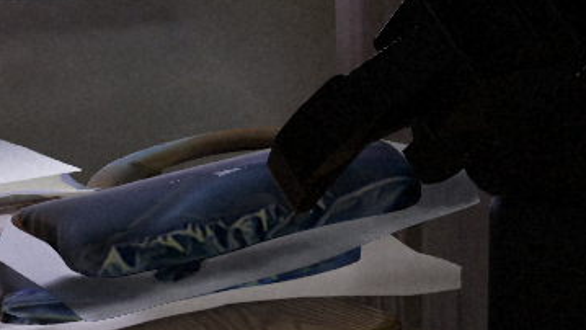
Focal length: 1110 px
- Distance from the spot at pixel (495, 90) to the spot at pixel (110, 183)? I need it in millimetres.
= 1192
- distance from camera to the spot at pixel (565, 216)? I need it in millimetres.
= 837
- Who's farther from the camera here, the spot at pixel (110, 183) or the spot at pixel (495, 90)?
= spot at pixel (110, 183)
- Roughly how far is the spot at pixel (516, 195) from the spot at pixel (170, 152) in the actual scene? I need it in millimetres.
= 977
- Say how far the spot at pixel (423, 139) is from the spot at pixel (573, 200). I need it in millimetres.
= 267
